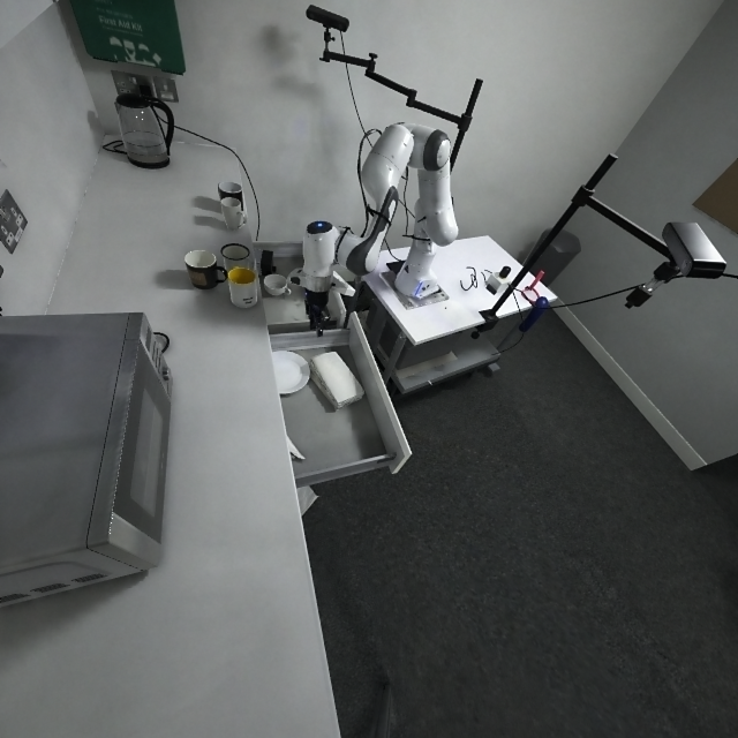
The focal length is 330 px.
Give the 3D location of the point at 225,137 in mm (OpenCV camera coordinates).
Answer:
(-743, -1197, 1693)

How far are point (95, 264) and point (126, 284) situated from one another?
13.6cm

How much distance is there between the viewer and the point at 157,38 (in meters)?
1.304

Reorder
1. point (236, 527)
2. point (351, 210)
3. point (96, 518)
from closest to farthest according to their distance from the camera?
1. point (96, 518)
2. point (236, 527)
3. point (351, 210)

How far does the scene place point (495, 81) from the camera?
1.854 meters

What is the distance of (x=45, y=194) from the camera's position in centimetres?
97.5

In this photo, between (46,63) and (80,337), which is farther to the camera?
(46,63)

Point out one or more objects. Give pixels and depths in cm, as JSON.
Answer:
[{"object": "wall socket", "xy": [10, 227], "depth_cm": 80.0}, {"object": "plain mug", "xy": [233, 204], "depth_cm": 128.1}, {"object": "black mug", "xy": [201, 277], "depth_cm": 103.9}, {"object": "clear glass kettle", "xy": [132, 120], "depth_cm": 131.4}]

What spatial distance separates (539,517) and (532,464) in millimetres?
315

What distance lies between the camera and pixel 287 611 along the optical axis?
62.5 cm

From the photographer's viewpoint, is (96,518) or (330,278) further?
(330,278)

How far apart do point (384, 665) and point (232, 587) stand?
105.6cm

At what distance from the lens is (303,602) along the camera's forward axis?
639mm

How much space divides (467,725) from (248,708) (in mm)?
1205

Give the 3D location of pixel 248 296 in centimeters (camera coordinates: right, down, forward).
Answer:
(-38.4, -23.0, 104.2)

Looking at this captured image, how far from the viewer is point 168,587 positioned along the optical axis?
609 millimetres

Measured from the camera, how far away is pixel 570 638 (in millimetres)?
1490

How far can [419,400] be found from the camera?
2119 mm
